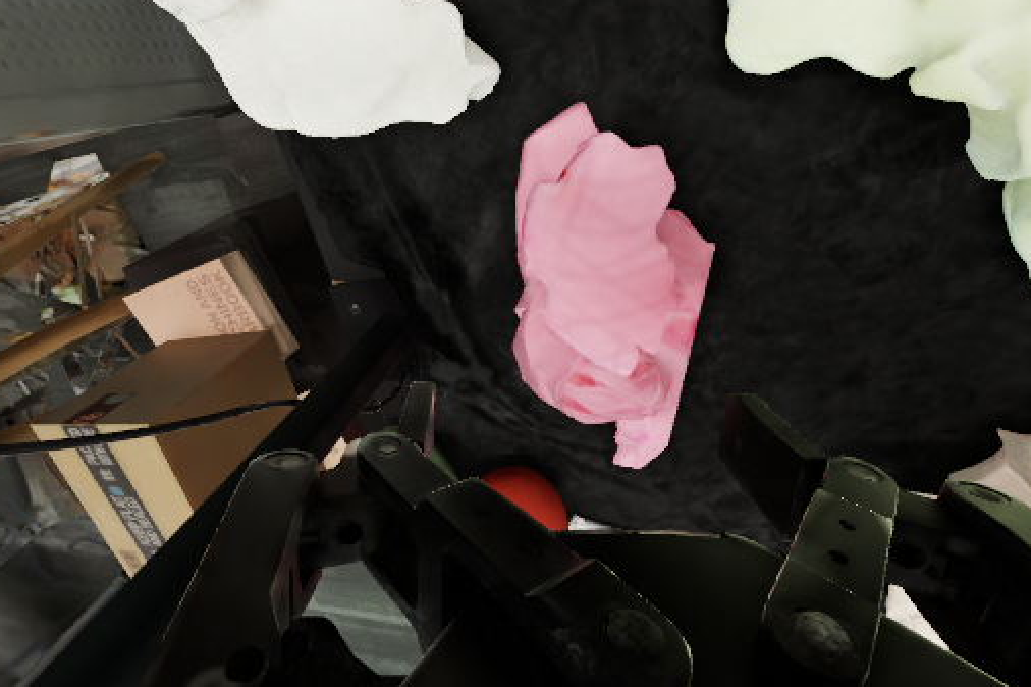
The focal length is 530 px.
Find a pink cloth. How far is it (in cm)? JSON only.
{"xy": [648, 259], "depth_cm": 30.9}
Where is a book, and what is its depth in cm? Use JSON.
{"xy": [202, 294], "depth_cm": 88.6}
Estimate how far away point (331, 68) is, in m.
0.284
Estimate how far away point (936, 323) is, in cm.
29.6
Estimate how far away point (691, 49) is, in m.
0.271
